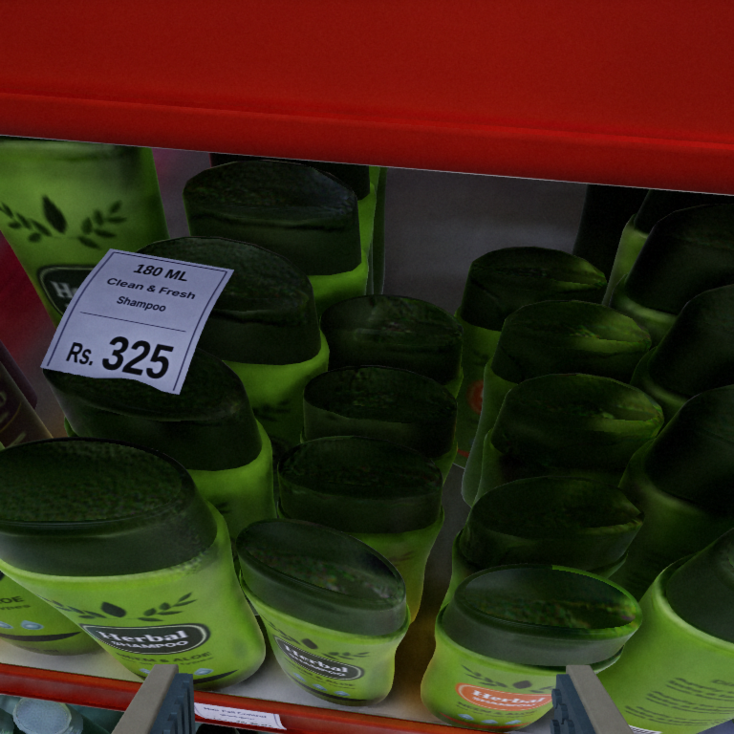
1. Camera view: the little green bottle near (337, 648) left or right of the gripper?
left
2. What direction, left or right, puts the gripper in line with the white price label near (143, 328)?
left
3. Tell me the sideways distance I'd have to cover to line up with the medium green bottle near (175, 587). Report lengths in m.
left: 0.06 m
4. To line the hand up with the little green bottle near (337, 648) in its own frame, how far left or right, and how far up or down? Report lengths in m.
left: 0.01 m, then down: 0.04 m
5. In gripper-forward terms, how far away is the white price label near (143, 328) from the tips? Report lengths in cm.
around 8 cm
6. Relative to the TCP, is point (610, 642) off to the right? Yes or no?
yes
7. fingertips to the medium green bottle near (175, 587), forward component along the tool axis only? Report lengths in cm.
around 7 cm
